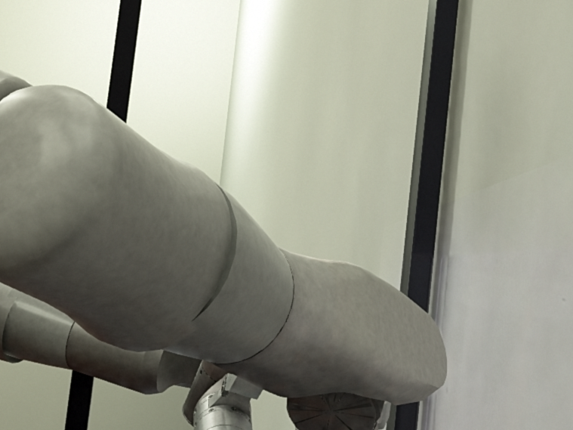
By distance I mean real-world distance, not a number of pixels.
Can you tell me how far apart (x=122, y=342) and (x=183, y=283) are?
0.047 metres

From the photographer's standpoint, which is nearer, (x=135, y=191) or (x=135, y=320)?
(x=135, y=191)

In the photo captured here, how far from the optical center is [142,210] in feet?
1.647

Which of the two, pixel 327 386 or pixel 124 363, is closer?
pixel 327 386

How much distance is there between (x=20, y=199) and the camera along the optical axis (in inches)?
18.83

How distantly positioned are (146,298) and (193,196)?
0.171 feet

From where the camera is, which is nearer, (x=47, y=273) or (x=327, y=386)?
(x=47, y=273)

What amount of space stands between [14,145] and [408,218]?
1000 millimetres

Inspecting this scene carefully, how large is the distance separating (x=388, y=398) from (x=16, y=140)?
33.4 centimetres

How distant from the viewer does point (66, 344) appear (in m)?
1.233

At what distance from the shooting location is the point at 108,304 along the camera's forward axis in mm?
524

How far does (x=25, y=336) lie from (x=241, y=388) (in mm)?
275

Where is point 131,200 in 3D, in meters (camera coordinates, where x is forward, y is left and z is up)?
(0.495, 0.064, 0.006)

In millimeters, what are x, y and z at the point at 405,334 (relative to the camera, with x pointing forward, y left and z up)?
(730, -74, -74)

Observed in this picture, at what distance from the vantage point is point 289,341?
0.644 meters

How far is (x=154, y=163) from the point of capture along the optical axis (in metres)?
0.518

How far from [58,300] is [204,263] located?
0.233 ft

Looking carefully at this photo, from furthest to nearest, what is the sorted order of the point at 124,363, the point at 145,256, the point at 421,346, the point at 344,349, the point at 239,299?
1. the point at 124,363
2. the point at 421,346
3. the point at 344,349
4. the point at 239,299
5. the point at 145,256

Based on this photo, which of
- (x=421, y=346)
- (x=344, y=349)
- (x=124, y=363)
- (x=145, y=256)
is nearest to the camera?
(x=145, y=256)

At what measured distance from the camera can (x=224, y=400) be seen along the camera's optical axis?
1135 millimetres

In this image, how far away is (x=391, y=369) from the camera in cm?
70.1

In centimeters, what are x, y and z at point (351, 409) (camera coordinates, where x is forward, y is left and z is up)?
(75.1, -4.1, -12.3)

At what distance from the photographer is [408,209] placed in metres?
1.459
